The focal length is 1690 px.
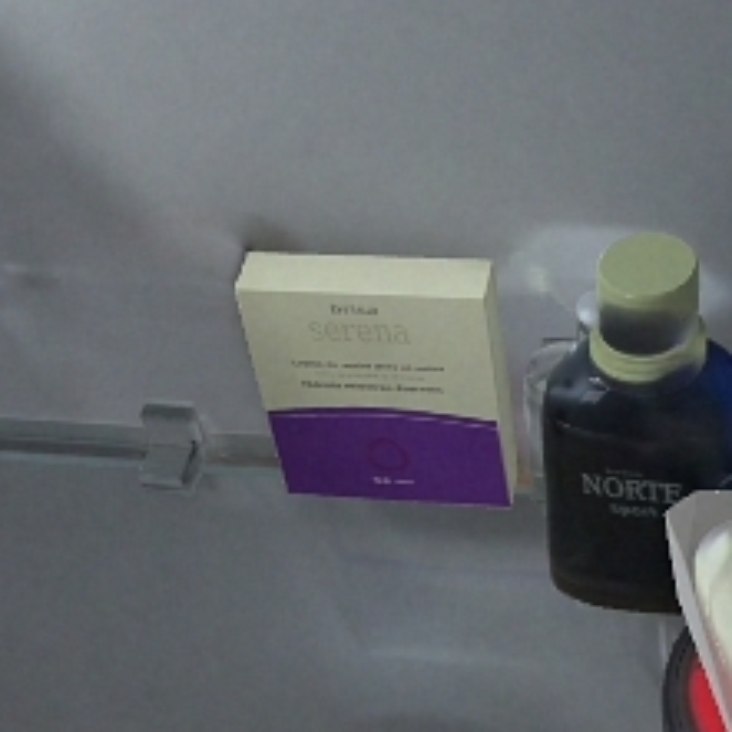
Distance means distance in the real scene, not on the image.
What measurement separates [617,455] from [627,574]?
58 mm

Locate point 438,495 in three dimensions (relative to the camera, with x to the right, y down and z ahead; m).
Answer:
(0.029, 0.050, 0.664)

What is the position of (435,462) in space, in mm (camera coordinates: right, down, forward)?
(27, 37, 650)

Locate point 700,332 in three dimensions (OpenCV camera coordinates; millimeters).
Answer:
(109, -11, 547)

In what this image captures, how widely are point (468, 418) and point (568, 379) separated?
0.074m

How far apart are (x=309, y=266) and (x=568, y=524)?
0.130 meters

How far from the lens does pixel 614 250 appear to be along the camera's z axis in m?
0.537

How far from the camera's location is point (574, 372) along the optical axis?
22.05 inches

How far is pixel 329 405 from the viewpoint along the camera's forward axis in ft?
2.098

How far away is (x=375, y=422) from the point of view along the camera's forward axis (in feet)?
2.101

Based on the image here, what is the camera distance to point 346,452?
0.657 meters

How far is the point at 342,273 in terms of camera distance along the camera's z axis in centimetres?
60.1

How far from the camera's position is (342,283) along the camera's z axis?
0.597m

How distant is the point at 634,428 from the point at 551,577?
9.5 centimetres

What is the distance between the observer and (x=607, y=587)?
0.608 meters

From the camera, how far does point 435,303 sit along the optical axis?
0.587 metres
